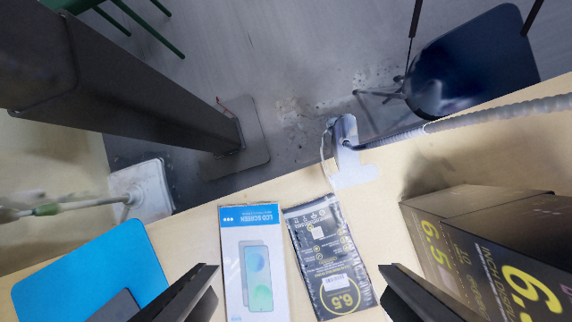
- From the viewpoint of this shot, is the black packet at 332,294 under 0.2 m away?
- no
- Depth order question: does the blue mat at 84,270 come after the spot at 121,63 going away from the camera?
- no
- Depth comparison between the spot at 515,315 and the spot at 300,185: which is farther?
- the spot at 300,185
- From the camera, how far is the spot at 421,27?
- approx. 1.002 m
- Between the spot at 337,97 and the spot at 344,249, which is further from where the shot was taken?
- the spot at 337,97
